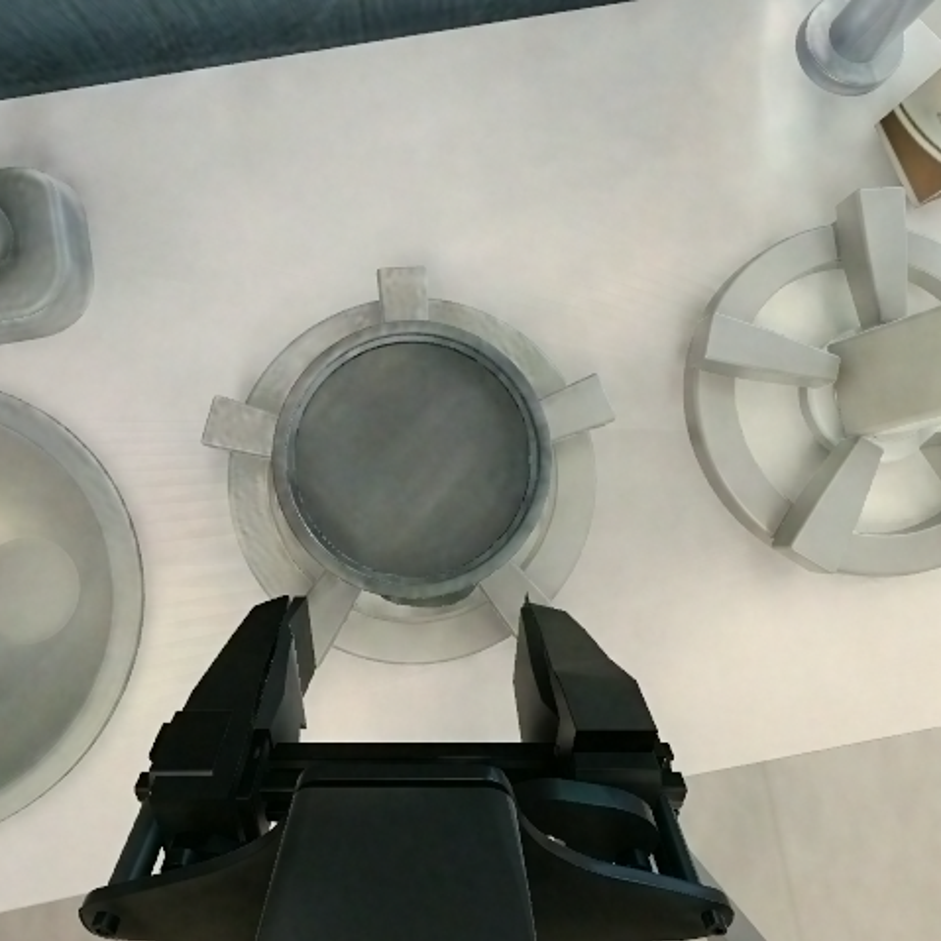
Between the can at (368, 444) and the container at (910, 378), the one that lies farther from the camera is the container.
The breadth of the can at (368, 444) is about 0.065 m.
